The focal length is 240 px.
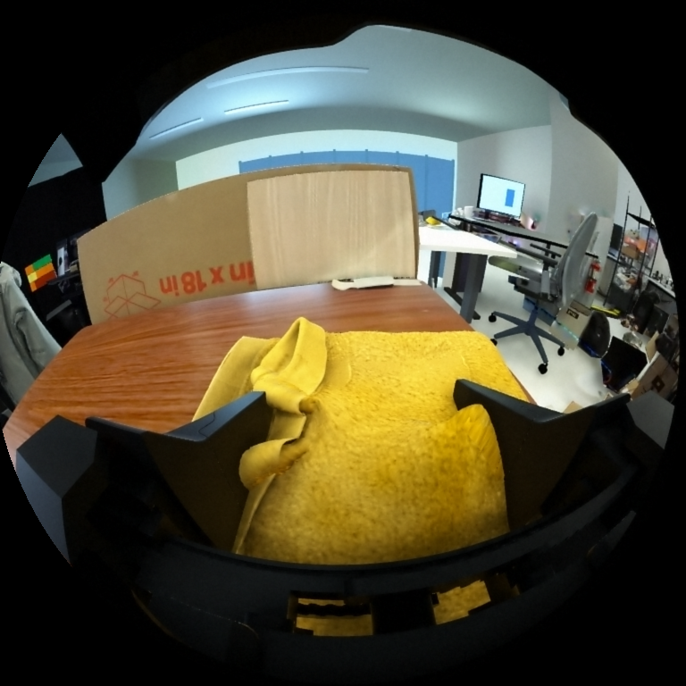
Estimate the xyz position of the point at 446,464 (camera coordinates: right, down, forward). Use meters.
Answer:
(0.037, 0.044, 0.075)

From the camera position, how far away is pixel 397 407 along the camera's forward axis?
11.6 centimetres

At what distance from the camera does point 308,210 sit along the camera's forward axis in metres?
0.274

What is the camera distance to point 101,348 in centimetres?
20.1

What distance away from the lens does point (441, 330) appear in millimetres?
201

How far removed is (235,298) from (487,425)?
0.287 meters

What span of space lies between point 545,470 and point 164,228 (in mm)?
431

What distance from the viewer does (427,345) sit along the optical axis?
13.9 centimetres

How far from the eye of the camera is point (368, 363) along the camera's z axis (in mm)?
136

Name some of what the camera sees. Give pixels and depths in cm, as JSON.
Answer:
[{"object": "grey chair", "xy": [564, 287], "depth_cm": 93.6}, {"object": "white tape", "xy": [375, 281], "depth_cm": 28.4}, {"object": "light wood grain board", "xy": [372, 221], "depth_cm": 28.3}, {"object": "brown cardboard sheet", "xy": [117, 261], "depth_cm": 25.8}]

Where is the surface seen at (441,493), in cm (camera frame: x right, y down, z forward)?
(3.5, 5.3, 6.9)

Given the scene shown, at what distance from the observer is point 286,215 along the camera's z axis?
0.274 m

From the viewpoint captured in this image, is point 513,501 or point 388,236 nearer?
point 513,501

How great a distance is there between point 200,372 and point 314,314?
0.117 m

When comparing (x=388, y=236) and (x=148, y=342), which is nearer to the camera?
(x=148, y=342)

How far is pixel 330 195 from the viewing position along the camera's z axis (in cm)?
26.8

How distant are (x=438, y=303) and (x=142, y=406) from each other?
11.38 inches

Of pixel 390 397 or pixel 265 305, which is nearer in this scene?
pixel 390 397
